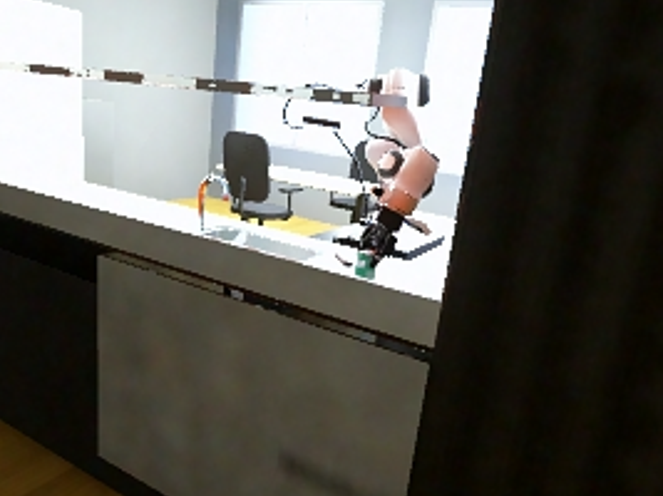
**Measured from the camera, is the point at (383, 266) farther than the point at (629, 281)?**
yes

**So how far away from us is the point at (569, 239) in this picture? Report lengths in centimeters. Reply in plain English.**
From the lens, the point at (569, 239) is about 92 centimetres away.

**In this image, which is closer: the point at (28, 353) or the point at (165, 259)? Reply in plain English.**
From the camera's viewpoint, the closer of the point at (28, 353) and the point at (165, 259) is the point at (165, 259).

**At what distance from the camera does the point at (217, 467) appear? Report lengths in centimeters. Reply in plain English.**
The point at (217, 467) is at a depth of 148 centimetres.

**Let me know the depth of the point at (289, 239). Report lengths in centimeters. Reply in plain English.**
From the viewpoint of this photo, the point at (289, 239) is 187 centimetres away.

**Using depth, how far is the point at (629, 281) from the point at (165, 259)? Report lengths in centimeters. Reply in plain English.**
A straight line from the point at (629, 281) to the point at (165, 259) would be 113 centimetres long.

